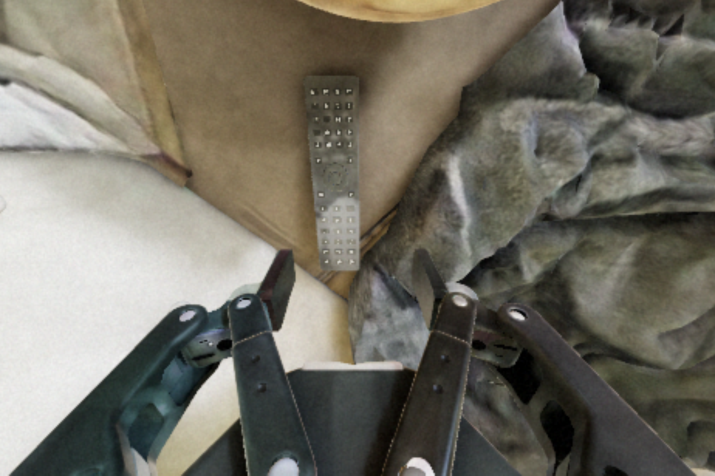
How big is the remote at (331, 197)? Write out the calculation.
Actual span ≈ 18.2 cm
Edge pixels: (331, 76), (331, 270)
Apparent span = 270 − 76 = 194 px
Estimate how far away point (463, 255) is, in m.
0.208
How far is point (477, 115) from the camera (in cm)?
20.2
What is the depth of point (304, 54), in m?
0.201
